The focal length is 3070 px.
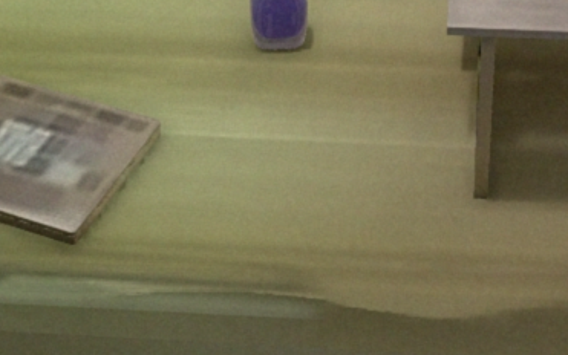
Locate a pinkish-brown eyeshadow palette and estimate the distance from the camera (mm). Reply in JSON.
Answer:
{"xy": [58, 185], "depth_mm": 1643}

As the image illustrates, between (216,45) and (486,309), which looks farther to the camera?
(216,45)

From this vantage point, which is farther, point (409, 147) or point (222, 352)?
point (409, 147)

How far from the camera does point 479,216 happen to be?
1.638 meters

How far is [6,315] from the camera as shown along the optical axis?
1.582 m

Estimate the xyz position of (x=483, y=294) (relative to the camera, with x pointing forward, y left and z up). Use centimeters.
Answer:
(159.3, -10.3, -6.1)

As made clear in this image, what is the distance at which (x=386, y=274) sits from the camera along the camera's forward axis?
1.605m

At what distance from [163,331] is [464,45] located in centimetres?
28.4

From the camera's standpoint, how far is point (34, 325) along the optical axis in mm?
1577

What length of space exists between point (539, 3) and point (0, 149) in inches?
12.05

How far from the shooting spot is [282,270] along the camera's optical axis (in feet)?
5.274

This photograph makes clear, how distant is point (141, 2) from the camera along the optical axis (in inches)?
69.97

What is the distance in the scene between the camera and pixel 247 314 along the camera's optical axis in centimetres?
158.3

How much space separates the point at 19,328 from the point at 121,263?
0.070 metres

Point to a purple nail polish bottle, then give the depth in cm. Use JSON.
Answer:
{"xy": [277, 16], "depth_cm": 172.5}

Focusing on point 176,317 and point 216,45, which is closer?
point 176,317

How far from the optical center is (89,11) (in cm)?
177.1

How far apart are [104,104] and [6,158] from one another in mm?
68

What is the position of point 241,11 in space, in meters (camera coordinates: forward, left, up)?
(1.770, 0.025, 0.096)
